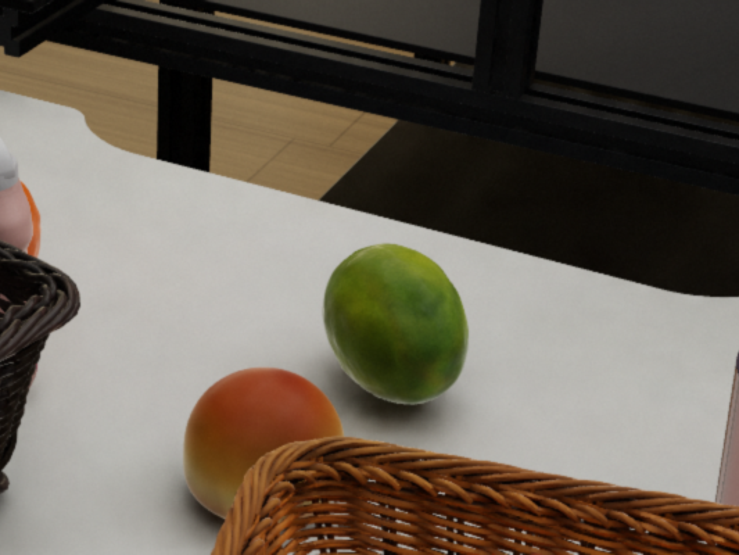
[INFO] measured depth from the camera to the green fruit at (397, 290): 86 centimetres
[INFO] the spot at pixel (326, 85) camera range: 121 centimetres
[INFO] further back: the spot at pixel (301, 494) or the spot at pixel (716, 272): the spot at pixel (716, 272)
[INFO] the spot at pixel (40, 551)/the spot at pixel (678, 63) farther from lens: the spot at pixel (678, 63)
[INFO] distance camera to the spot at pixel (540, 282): 100 centimetres
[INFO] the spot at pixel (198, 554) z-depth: 78 centimetres
